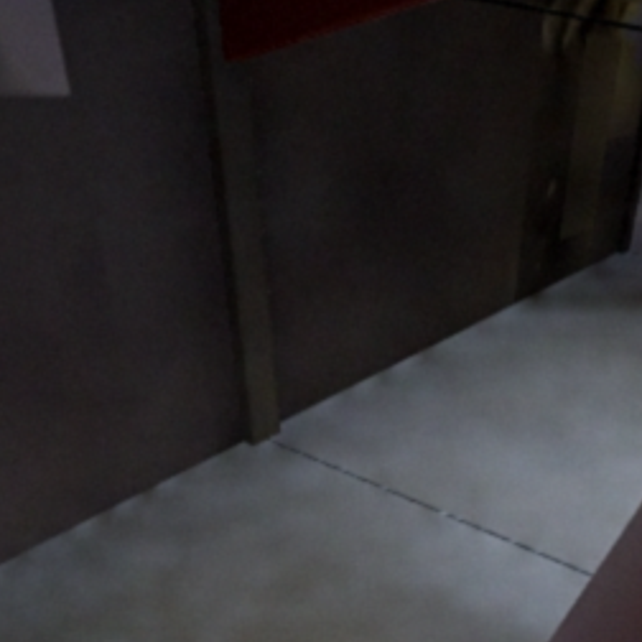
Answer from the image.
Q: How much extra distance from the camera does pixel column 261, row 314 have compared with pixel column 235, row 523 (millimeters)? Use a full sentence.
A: Depth-wise, pixel column 261, row 314 exceeds pixel column 235, row 523 by 84 mm.
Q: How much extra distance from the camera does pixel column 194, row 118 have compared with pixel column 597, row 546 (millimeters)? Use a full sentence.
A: Depth-wise, pixel column 194, row 118 exceeds pixel column 597, row 546 by 77 mm.
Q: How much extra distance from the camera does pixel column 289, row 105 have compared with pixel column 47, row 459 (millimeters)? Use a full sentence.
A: Depth-wise, pixel column 289, row 105 exceeds pixel column 47, row 459 by 105 mm.
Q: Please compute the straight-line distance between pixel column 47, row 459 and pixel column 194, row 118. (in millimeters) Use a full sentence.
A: Between pixel column 47, row 459 and pixel column 194, row 118, the distance is 236 mm.
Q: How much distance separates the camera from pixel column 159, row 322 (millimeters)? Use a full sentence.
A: In this image, the depth of pixel column 159, row 322 is roughly 442 mm.
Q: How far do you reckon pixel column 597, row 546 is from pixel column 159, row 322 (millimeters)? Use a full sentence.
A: From pixel column 597, row 546 to pixel column 159, row 322 it is 323 mm.
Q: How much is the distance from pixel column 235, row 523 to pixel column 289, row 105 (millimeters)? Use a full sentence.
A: A straight line from pixel column 235, row 523 to pixel column 289, row 105 would be 304 mm long.
